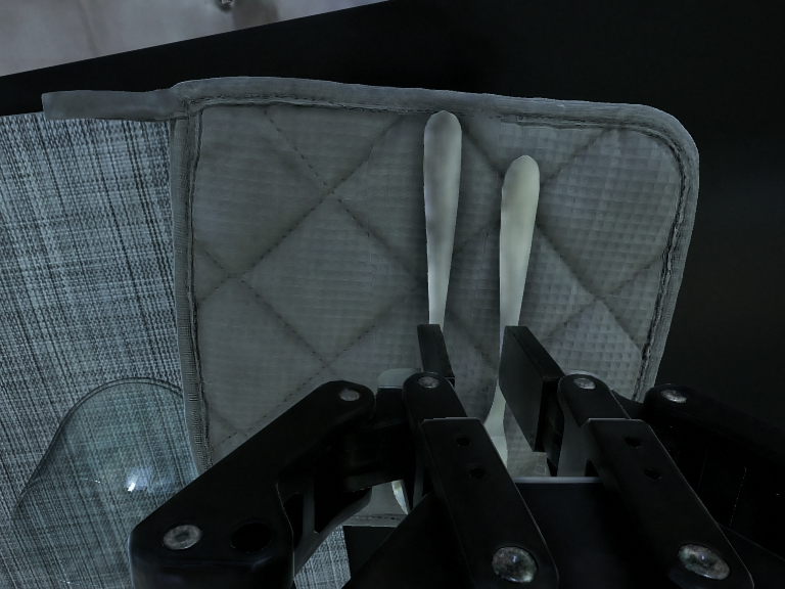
- point (197, 362) ahead of fingertips along the gripper's pointing direction: 5.7 cm
- lens-to-point (781, 177) distance: 33.6 cm
- camera-to-point (517, 33) distance: 30.4 cm
